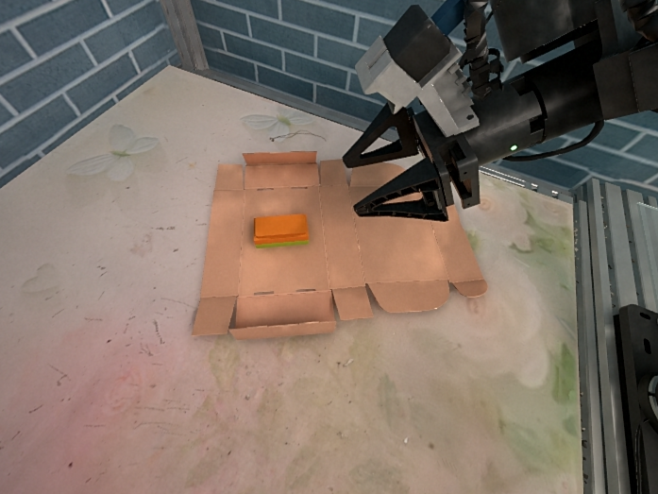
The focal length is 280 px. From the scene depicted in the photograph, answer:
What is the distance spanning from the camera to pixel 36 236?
31.8cm

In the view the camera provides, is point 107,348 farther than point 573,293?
No

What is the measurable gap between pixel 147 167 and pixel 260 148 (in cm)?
15.7

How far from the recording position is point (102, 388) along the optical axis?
26.1cm

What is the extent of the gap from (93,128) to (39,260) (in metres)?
0.217

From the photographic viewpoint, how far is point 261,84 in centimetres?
53.6

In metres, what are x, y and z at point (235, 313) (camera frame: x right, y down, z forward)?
(-0.101, 0.067, 0.302)

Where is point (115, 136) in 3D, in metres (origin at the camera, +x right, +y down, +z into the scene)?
(-0.320, -0.166, 0.399)

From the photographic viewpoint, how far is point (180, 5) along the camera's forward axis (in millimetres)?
438

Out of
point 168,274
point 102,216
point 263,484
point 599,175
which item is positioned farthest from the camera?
point 599,175

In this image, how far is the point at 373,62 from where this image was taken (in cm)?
17.8

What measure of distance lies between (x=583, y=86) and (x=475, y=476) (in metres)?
0.315

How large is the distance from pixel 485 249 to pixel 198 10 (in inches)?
23.69

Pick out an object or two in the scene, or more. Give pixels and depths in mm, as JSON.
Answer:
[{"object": "brown cardboard box", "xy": [234, 265], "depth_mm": 323}]

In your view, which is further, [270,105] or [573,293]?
[270,105]

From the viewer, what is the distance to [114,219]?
33.8cm

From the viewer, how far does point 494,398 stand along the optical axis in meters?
0.291

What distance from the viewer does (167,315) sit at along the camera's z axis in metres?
0.294
